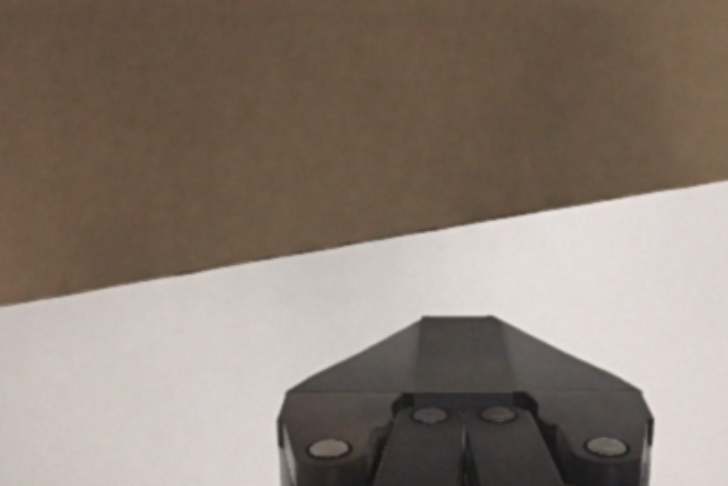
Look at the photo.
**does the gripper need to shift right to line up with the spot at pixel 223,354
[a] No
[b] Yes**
a

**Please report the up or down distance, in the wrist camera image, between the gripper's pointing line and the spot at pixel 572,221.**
Up by 0.8cm.

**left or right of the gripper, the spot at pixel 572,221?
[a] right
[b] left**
a

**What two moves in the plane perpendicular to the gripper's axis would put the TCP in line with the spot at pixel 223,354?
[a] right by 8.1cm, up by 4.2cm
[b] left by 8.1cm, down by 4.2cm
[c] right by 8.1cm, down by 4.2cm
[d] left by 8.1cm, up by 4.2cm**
b

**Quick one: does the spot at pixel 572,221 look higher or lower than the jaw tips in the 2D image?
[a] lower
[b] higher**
b

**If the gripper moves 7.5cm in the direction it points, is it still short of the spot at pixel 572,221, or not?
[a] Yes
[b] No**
a

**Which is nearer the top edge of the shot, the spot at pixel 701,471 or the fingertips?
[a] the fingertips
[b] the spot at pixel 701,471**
a

